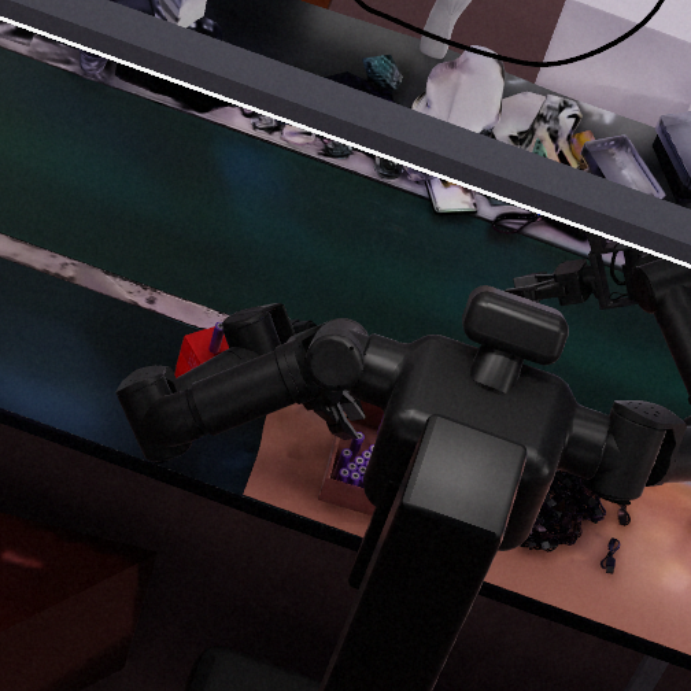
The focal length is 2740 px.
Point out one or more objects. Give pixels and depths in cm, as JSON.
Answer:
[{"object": "grey rectangular container", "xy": [680, 141], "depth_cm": 512.0}]

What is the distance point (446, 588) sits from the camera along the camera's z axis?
3.82 meters

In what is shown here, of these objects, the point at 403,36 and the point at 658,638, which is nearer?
the point at 658,638

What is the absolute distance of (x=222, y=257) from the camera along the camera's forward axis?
477.2 cm

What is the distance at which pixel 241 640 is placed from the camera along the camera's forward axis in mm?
5181

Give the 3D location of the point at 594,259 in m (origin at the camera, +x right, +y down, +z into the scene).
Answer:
(0.404, -0.139, 4.437)

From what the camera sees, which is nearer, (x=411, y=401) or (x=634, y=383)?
(x=411, y=401)

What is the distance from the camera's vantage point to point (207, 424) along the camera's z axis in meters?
4.03

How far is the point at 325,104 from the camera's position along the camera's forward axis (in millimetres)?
3552

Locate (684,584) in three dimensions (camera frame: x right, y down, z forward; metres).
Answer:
(0.565, 0.399, 4.555)

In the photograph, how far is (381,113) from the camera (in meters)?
3.56

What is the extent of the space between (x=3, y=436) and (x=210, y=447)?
0.94 m

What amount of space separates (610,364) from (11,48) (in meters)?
1.22

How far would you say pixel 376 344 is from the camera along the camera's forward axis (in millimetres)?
3998

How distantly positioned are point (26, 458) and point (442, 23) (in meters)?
1.17

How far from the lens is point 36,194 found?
15.644 feet

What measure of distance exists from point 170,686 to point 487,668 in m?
0.62

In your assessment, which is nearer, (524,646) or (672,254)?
(672,254)
